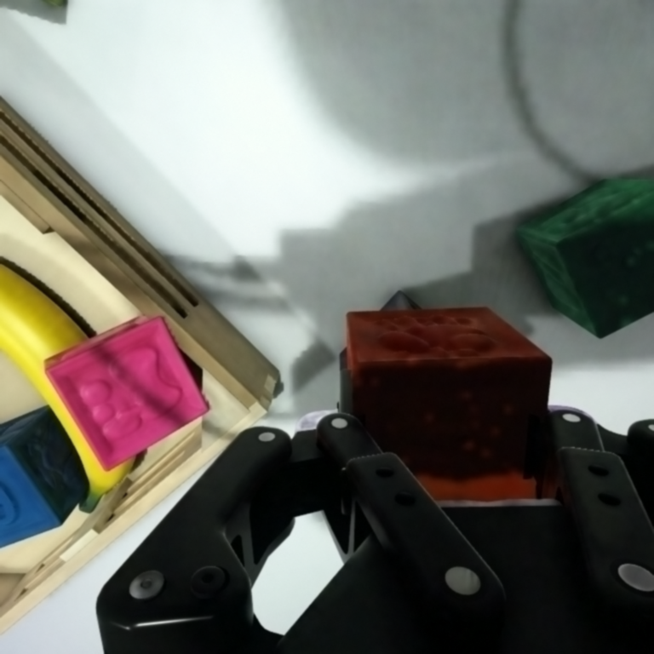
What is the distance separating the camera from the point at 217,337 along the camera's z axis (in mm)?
253

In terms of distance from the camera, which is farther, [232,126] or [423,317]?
[232,126]

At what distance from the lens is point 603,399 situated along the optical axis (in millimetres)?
296

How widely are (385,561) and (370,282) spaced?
204 millimetres

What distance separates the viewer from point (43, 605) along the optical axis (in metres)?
0.354

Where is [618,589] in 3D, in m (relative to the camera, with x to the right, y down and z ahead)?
(0.042, 0.037, 0.068)

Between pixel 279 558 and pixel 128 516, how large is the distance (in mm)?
122

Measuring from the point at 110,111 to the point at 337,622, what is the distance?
0.859 ft

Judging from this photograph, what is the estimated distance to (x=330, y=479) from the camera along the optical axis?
0.395 feet

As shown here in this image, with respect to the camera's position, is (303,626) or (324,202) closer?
(303,626)

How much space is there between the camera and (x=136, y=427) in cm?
22.2

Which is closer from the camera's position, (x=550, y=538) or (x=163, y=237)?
(x=550, y=538)

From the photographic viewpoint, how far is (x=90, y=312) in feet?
0.909

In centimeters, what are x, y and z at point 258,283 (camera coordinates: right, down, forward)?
(-4.0, -2.5, 27.5)

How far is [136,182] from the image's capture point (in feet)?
0.848

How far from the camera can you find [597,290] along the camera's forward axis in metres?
0.221

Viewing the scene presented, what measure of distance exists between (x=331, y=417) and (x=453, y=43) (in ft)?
0.683

